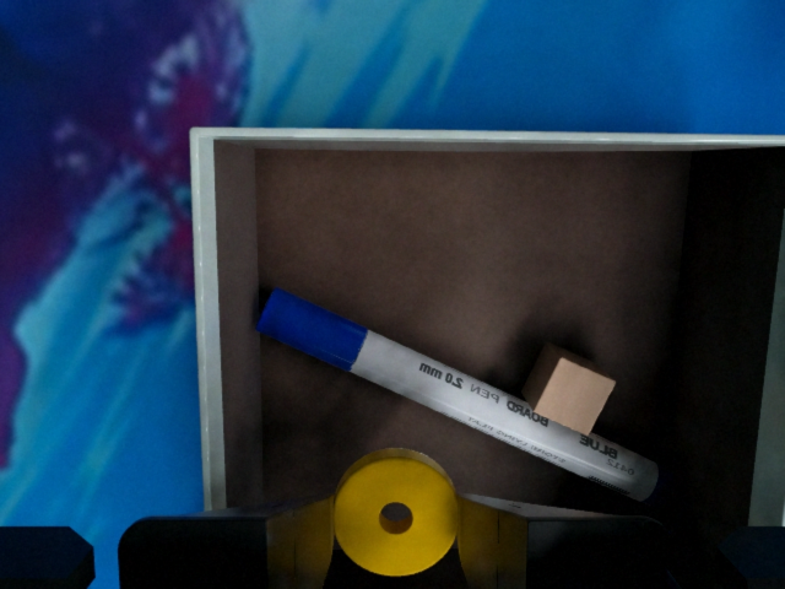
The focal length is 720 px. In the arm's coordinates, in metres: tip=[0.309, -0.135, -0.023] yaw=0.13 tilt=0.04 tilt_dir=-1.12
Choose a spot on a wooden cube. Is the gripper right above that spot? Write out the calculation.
Wooden cube: at (578, 403)
Where the gripper would land: (397, 454)
Error right in the image ≈ 0.057 m
Error up in the image ≈ 0.026 m
Image right, in the arm's axes = (cos(yaw), sin(yaw)) = (cos(0.13), sin(0.13)) = (0.992, 0.130)
Image up, in the arm's axes = (-sin(yaw), cos(yaw)) = (-0.130, 0.992)
Move = error right · image right + error up · image up = 0.057 · (0.992, 0.130) + 0.026 · (-0.130, 0.992) = (0.053, 0.033) m
Goal = tip + move = (0.309, -0.135) + (0.053, 0.033) = (0.362, -0.102) m
Length of the move = √(0.053² + 0.033²) = 0.062 m
Lined up (within 0.02 m)? 0.062 ≥ 0.02, so no
